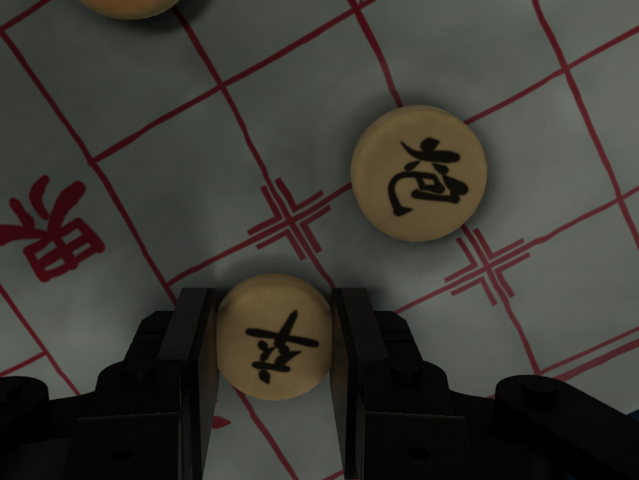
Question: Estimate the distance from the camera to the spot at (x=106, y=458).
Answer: About 84 millimeters

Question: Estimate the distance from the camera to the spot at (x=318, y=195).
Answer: About 158 millimeters

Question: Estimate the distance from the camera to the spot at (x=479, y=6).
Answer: About 150 millimeters

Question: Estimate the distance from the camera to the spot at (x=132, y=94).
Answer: About 151 millimeters

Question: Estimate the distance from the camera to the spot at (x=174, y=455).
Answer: About 85 millimeters

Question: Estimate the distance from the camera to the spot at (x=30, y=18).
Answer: About 145 millimeters

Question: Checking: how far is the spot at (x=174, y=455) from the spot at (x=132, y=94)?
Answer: About 86 millimeters

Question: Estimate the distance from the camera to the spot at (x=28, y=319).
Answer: About 162 millimeters

